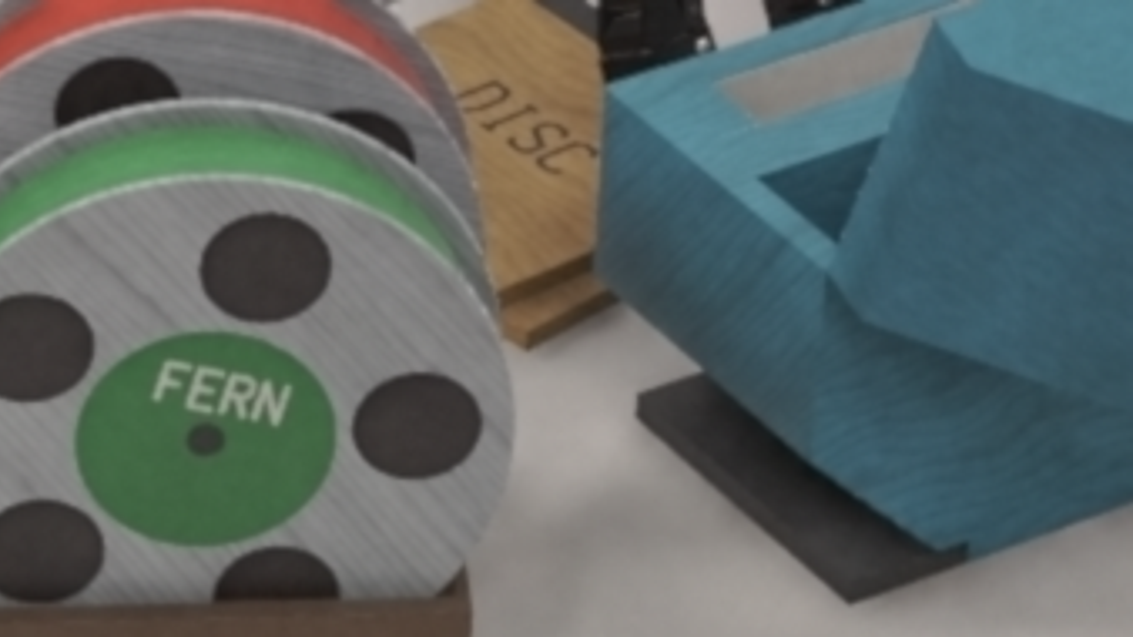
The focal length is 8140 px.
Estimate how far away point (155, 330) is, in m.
2.205
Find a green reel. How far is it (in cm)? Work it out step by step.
Position in the image: (206, 333)
Opposite edges: (196, 100), (207, 603)
Apparent span = √((207 − 196)² + (603 − 100)²) = 503 px
True span ≈ 14.4 cm
Depth = focal length × true span ÷ apparent span = 8140 × 14.4 ÷ 503 = 233.0 cm
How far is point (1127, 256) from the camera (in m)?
2.200
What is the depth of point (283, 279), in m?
2.197
